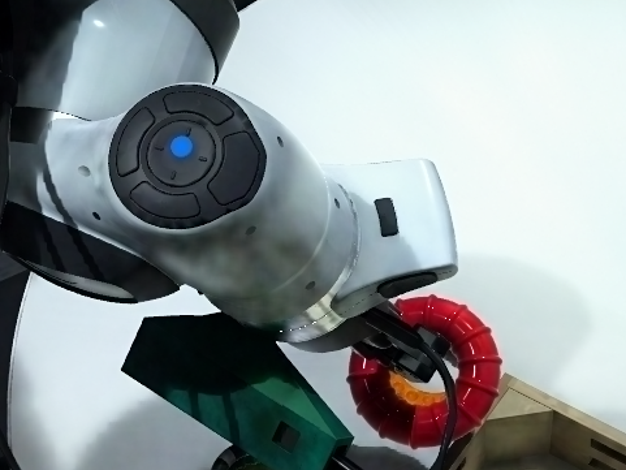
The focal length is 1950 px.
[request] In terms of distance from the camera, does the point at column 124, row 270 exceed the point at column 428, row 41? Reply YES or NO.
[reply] NO.
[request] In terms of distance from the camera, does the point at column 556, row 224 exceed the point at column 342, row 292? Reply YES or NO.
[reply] YES.
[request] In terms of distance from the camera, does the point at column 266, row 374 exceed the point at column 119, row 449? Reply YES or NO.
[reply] NO.
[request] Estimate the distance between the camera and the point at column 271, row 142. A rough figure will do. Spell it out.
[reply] Thirty-five inches.
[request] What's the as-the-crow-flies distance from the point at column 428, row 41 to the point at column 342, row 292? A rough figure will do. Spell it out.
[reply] Twenty-two inches.
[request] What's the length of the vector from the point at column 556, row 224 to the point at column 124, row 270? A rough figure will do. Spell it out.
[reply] Twenty-one inches.
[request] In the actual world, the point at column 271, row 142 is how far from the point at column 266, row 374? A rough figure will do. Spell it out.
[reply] Seven inches.
